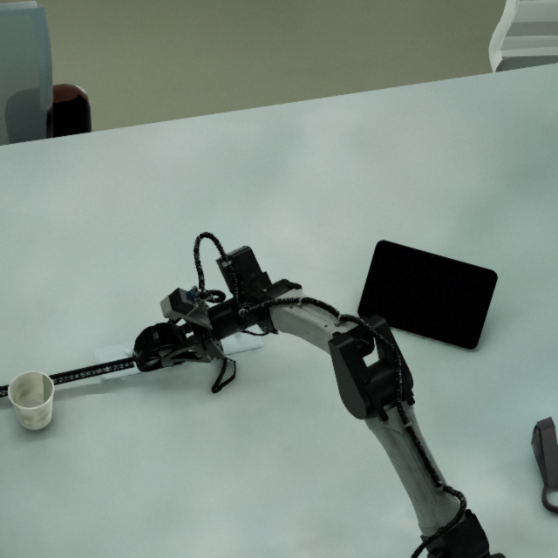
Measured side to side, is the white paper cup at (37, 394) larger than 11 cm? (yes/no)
no
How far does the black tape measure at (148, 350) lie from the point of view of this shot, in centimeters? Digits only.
189
